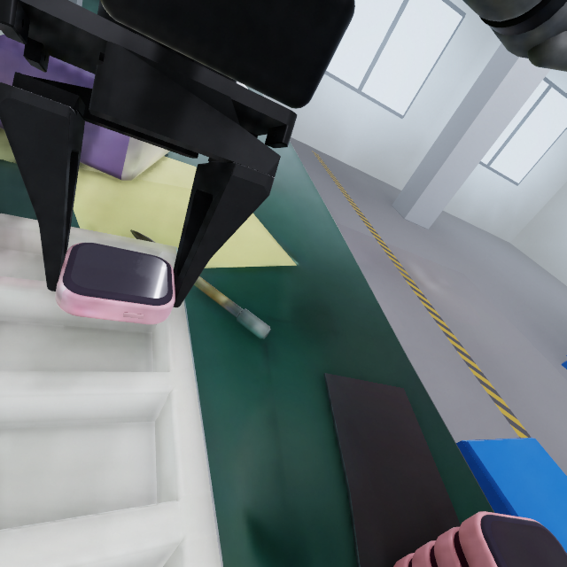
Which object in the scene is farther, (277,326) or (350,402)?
(277,326)

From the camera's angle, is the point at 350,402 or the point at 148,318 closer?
the point at 148,318

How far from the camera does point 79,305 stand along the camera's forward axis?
14.6 cm

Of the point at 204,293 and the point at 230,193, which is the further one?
the point at 204,293

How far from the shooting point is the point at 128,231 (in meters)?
0.306

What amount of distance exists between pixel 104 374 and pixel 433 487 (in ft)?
0.713

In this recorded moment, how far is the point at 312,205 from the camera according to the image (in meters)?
0.614

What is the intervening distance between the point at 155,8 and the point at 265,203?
1.536 feet

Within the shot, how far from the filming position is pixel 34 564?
0.103 m

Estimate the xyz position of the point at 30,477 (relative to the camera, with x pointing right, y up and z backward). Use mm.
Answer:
(-101, -78, -138)

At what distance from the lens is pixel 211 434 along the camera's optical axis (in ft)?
0.630

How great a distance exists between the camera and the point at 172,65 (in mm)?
119

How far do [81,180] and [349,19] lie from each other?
1.134 feet

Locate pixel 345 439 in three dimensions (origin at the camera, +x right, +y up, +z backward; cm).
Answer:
(4.1, -10.3, -22.7)

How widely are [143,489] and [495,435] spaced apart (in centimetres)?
195.5

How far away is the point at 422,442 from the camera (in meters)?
0.258

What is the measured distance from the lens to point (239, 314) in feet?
0.886
